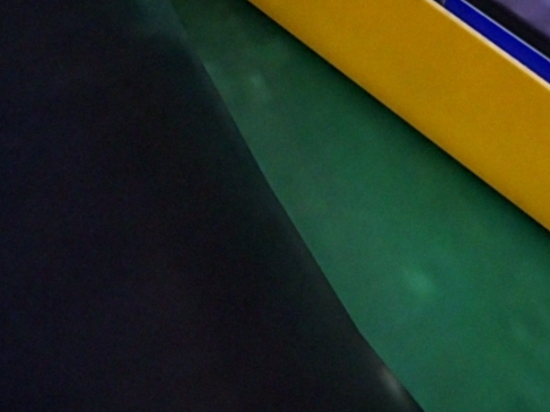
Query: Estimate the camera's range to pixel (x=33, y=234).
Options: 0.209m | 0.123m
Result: 0.209m
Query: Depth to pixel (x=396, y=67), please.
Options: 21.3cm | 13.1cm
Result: 21.3cm
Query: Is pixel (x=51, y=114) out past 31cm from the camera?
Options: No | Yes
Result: No
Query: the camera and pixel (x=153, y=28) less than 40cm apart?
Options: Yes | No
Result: Yes
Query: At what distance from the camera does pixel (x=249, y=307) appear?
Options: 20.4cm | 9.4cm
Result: 20.4cm
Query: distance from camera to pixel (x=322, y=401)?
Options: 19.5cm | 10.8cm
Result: 19.5cm
